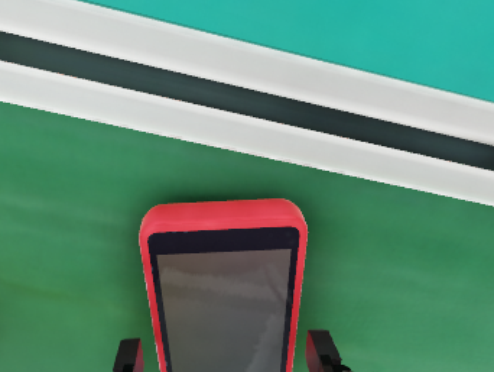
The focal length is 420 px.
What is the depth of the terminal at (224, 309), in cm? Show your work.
True size ≈ 6.1 cm
Edges: (150, 313), (298, 306)
Size in the image = √((298 − 150)² + (313 − 306)²) = 148 px
Depth = focal length × true size ÷ size in the image = 420 × 6.1 ÷ 148 = 17.3 cm
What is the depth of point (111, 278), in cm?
19.1
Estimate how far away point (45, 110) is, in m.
0.15
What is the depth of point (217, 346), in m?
0.18
